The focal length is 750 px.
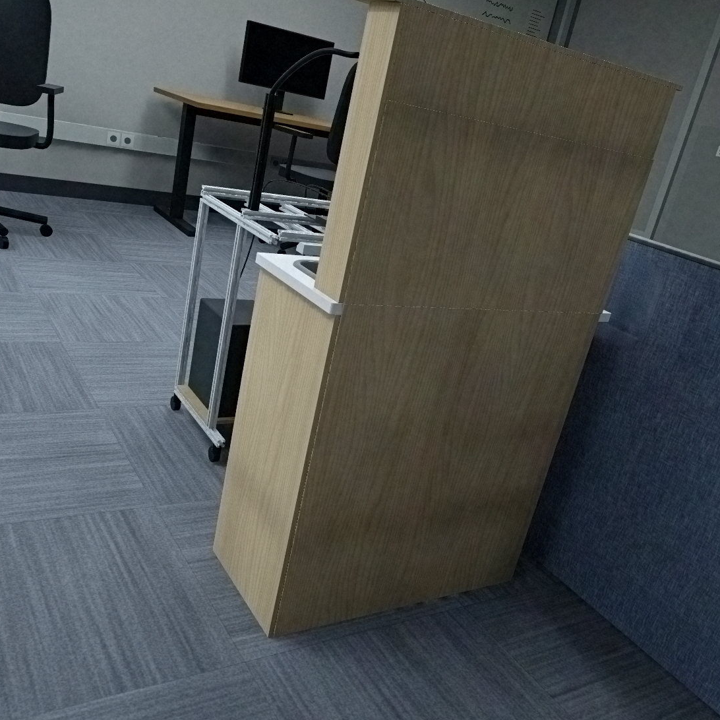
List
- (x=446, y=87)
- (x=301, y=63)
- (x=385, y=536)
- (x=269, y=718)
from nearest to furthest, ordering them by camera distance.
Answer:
1. (x=446, y=87)
2. (x=269, y=718)
3. (x=385, y=536)
4. (x=301, y=63)

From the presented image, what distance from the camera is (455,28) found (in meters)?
1.059

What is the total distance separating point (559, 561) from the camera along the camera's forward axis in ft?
5.649

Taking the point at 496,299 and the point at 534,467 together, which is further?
the point at 534,467

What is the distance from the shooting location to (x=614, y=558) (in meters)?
1.597

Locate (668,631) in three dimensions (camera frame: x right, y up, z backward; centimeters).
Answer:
(61.6, -54.2, -149.1)

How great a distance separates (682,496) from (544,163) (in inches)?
28.05

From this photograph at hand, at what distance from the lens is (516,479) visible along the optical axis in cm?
154.7

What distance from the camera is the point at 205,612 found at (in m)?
1.373

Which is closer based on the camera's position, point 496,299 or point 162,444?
point 496,299

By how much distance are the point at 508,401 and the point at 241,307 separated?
85.4 cm

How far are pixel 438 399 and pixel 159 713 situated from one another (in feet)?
2.230

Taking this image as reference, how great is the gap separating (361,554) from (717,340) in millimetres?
776

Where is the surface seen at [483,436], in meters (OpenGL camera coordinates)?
(0.238, -0.147, -1.437)

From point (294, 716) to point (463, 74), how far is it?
102.6 centimetres

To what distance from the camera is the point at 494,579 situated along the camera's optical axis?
1648mm

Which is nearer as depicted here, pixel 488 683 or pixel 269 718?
pixel 269 718

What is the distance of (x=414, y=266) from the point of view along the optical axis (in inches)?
46.64

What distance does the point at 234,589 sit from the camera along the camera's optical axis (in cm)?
145.2

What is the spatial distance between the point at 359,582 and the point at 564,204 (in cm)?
78.8

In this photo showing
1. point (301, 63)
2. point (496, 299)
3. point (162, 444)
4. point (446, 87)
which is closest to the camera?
point (446, 87)

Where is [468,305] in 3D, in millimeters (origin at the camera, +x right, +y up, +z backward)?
(185, 93, -1280)

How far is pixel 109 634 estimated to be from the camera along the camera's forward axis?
1.272m
